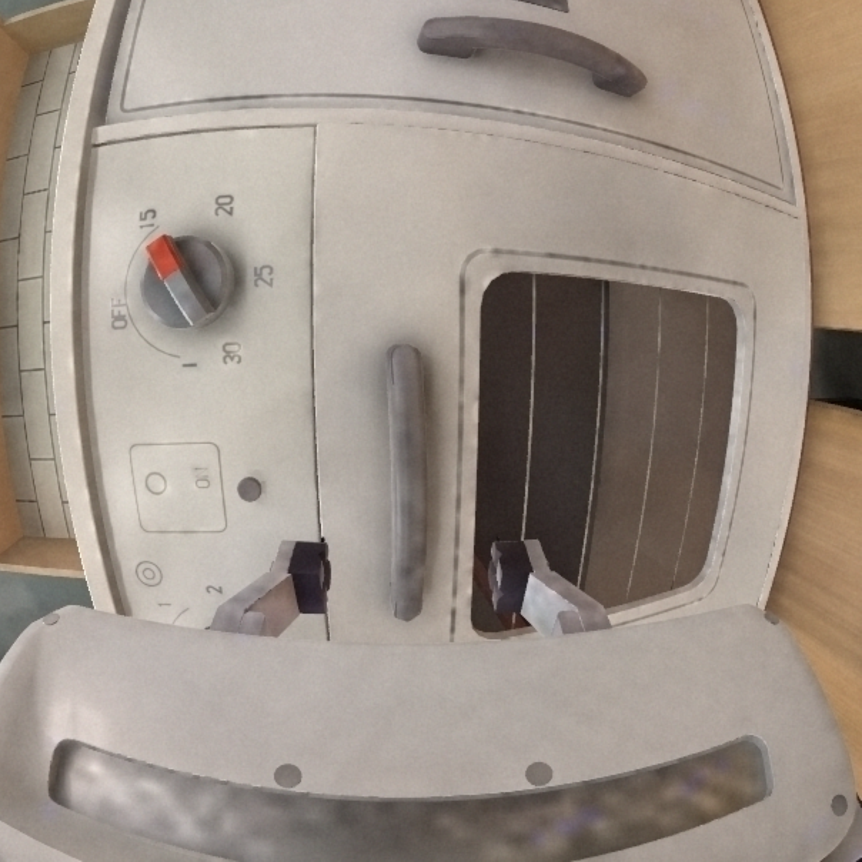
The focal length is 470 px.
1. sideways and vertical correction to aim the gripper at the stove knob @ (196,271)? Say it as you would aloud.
Eight centimetres to the left; eight centimetres up
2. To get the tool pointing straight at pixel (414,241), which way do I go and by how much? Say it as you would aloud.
Zero centimetres to the right; nine centimetres up
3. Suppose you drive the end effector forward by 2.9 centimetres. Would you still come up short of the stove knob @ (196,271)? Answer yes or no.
Yes
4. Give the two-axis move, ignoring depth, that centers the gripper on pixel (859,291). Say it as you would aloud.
Thirty-one centimetres to the right; nine centimetres up
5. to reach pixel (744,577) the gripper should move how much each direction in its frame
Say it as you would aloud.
Twenty-five centimetres to the right; twelve centimetres down; eight centimetres forward
